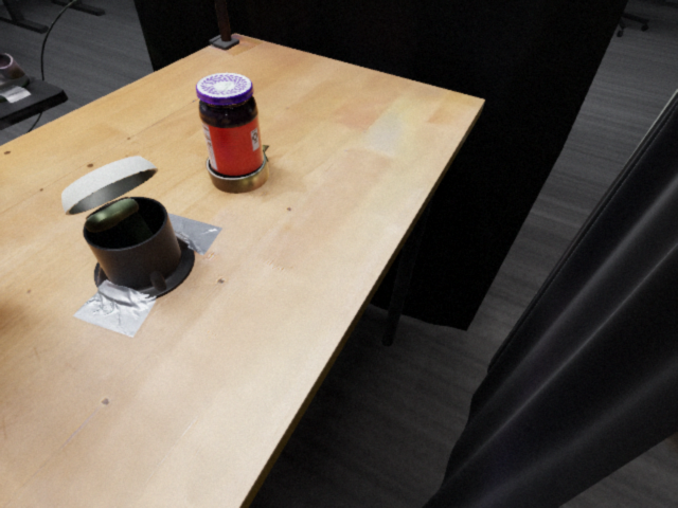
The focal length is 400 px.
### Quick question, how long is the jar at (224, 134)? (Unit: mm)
Around 96 mm long.

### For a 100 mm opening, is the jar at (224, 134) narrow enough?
Yes.

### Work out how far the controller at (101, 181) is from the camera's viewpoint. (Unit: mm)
Around 331 mm.

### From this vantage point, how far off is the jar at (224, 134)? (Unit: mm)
Roughly 479 mm.

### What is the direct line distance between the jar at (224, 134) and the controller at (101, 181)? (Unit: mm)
My estimate is 180 mm.

